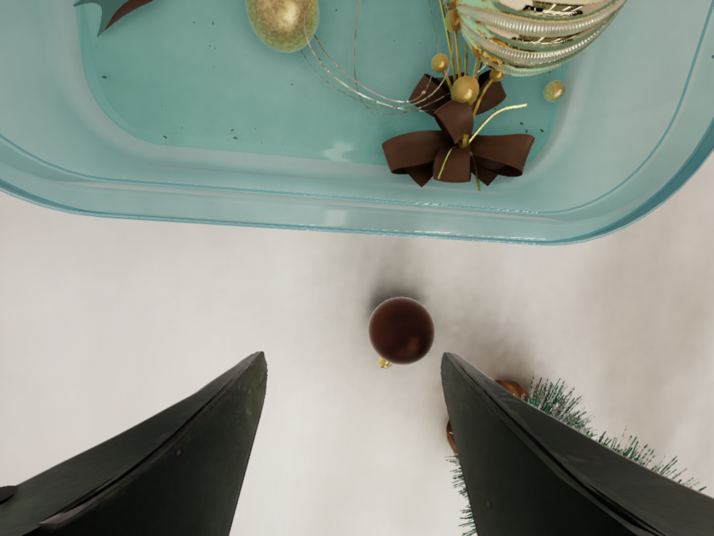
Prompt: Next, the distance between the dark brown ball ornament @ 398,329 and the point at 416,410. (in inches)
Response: around 4.6 inches

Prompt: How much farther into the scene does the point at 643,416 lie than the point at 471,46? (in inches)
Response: around 5.4 inches

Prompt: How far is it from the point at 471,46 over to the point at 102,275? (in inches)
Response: around 11.0 inches

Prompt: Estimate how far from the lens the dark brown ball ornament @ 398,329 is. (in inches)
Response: around 8.5 inches

